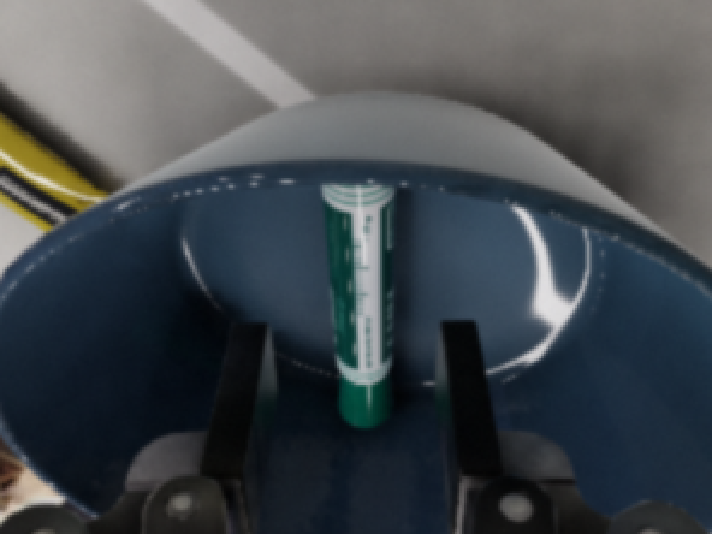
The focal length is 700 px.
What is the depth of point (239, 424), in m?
0.117
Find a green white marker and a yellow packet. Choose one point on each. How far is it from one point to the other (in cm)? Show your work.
Green white marker: pixel (362, 349), depth ≈ 20.0 cm
Yellow packet: pixel (54, 193), depth ≈ 18.9 cm
Difference in the image plane ≈ 9.4 cm
Depth difference = 20.0 - 18.9 = 1.1 cm
Distance = sqrt(difference in the image plane^2 + depth difference^2) = sqrt(9.4^2 + 1.1^2) = 9.5 cm
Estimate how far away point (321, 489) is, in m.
0.235
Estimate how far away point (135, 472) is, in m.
0.113
